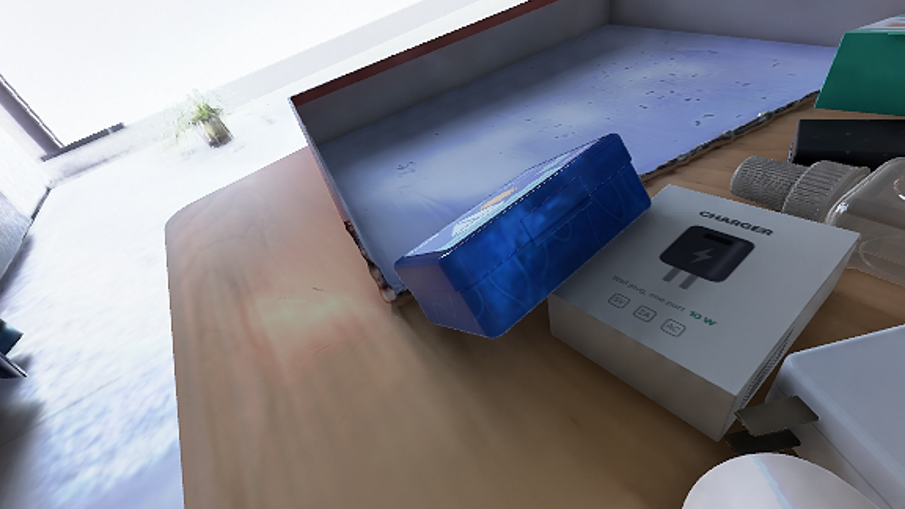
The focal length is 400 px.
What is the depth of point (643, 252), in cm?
13.6
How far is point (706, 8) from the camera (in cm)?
30.6
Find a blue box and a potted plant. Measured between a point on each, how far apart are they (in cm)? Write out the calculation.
Blue box: at (465, 261), depth: about 11.7 cm
Potted plant: at (214, 131), depth: about 171.9 cm
Offset in the image plane: about 101.5 cm
Depth offset = 171.9 - 11.7 = 160.2 cm
Total distance = sqrt(offset in the image plane^2 + depth offset^2) = sqrt(101.5^2 + 160.2^2) = 189.6 cm
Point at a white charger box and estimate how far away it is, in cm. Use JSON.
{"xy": [726, 269], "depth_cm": 12.2}
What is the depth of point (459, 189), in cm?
24.1
